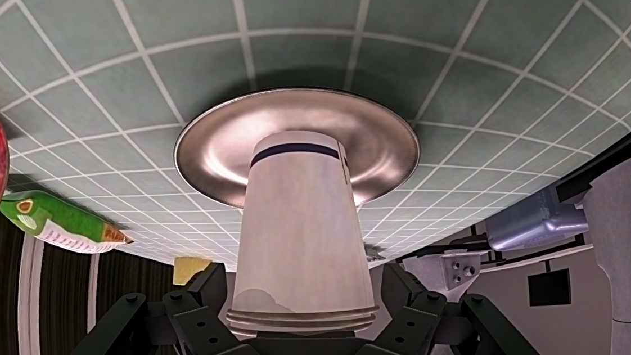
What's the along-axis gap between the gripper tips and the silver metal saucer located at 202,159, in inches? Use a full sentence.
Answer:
The fingertips would draw level with the silver metal saucer located at 202,159 after a forward move of 0.6 inches.
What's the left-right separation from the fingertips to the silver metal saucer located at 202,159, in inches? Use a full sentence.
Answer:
The arm's lateral step to align the jaws with the silver metal saucer located at 202,159 is 2.4 inches to the left.
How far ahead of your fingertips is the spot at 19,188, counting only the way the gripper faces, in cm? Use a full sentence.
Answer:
The spot at 19,188 lies ahead of the gripper tips, along the gripper axis, by 3.7 centimetres.
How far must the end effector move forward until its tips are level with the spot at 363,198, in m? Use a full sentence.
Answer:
The forward offset of the spot at 363,198 from the gripper's fingertips along the gripper's pointing direction is 0.058 metres.
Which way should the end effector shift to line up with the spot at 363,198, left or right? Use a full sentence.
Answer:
Measured against the claw, the spot at 363,198 lies right.
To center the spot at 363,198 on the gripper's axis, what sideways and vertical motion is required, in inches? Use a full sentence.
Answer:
Aligning the claw with the spot at 363,198 in the gripper's frame takes 1.8 inches to the right and 1.4 inches up.
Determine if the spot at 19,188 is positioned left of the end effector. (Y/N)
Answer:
Y
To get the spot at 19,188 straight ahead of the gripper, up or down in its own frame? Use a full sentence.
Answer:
In gripper coordinates, pointing straight at the spot at 19,188 requires the gripper to move up.
